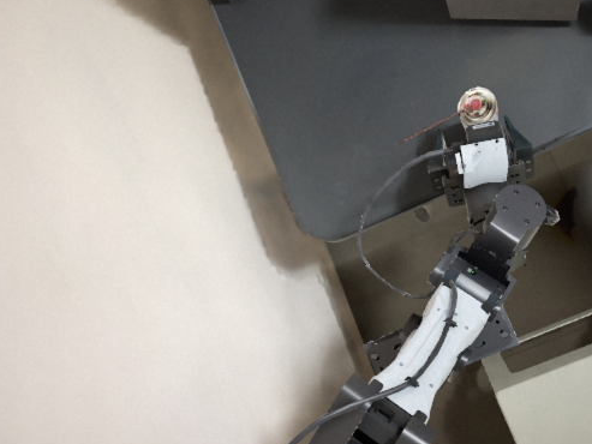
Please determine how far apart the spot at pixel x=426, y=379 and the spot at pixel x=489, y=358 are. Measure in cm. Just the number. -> 85.6
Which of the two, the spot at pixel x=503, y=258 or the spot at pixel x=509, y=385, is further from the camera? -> spot at pixel x=509, y=385
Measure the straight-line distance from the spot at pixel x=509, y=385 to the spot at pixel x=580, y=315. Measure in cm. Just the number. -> 35.3
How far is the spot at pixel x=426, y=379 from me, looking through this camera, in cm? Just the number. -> 64.6
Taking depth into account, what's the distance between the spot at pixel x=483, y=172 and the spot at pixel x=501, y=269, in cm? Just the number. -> 11.9
